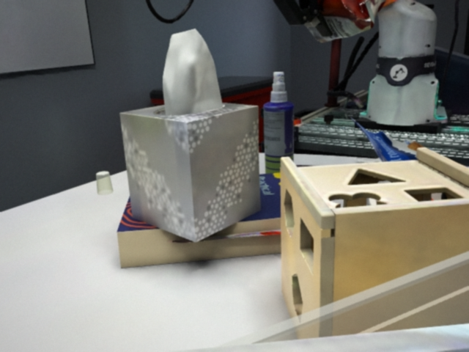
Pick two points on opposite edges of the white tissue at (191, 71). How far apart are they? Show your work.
Real span ≈ 5.9 cm
Edges: (162, 77), (215, 67)
Span in the image = sqrt((215 - 162)^2 + (77 - 67)^2) = 54 px
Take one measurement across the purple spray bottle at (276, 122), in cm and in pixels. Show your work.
Real span ≈ 5.0 cm
Edges: (263, 122), (293, 122)
Span in the image = 293 - 263 = 30 px
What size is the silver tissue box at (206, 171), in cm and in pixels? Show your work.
Real span ≈ 15.4 cm
Edges: (127, 175), (259, 170)
Span in the image = sqrt((259 - 127)^2 + (175 - 170)^2) = 132 px
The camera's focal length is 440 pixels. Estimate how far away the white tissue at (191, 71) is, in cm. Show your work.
Distance = focal length * real span / span in the image = 440 * 5.9 / 54 = 48.1 cm
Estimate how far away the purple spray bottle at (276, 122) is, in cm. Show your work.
Distance = focal length * real span / span in the image = 440 * 5.0 / 30 = 73.3 cm
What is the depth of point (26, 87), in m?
1.817
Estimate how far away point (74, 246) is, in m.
0.572
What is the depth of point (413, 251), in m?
0.286
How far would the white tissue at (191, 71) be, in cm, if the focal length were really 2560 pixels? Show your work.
Distance = focal length * real span / span in the image = 2560 * 5.9 / 54 = 279.7 cm
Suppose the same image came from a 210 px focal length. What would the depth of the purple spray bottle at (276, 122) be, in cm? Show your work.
Distance = focal length * real span / span in the image = 210 * 5.0 / 30 = 35.0 cm
